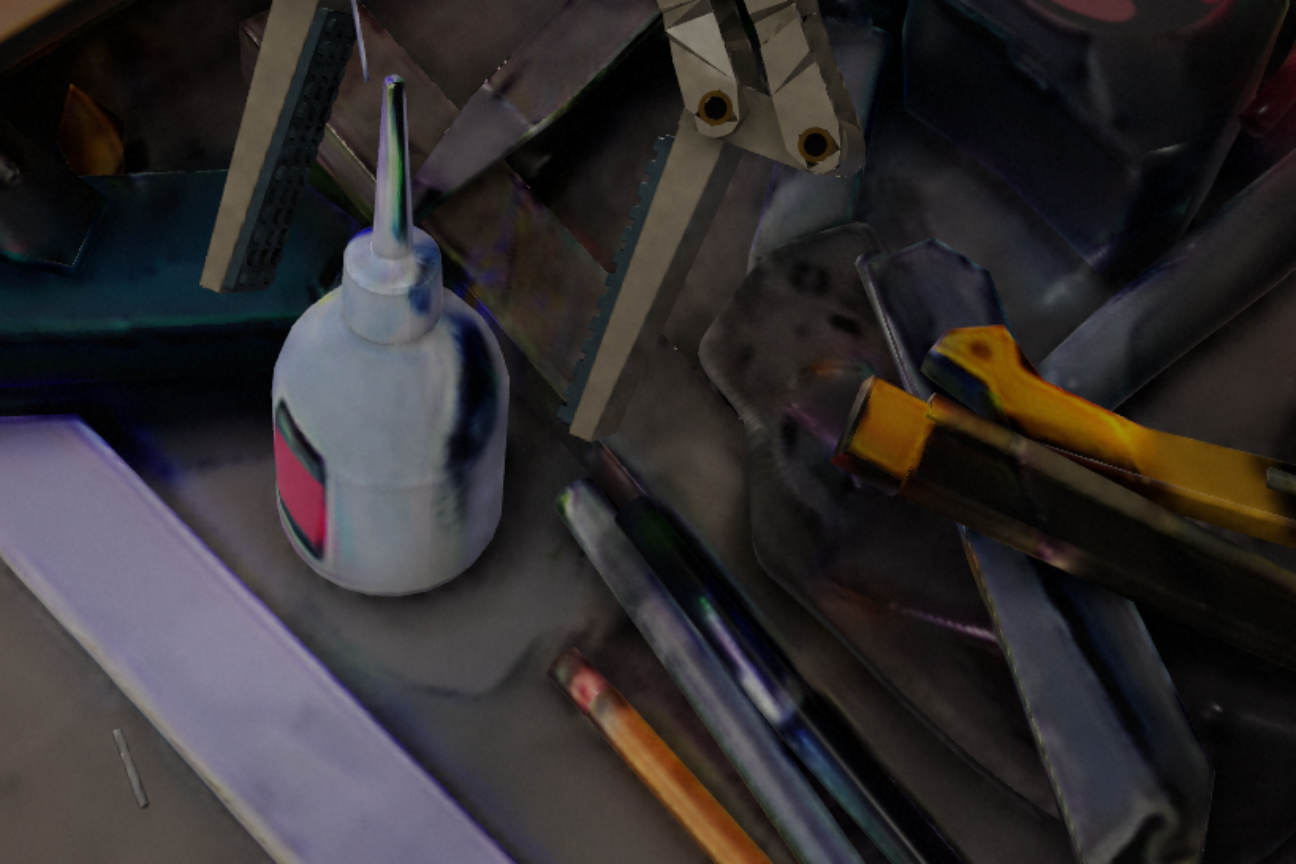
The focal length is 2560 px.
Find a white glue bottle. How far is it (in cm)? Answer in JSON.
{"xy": [435, 390], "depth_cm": 44.6}
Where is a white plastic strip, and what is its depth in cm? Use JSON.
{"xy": [117, 553], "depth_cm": 48.1}
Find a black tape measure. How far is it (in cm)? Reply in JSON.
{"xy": [1065, 48], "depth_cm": 53.2}
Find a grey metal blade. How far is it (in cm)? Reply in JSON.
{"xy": [575, 41], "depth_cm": 55.6}
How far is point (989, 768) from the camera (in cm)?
44.3
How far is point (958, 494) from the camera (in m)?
0.437
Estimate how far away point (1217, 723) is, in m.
0.447
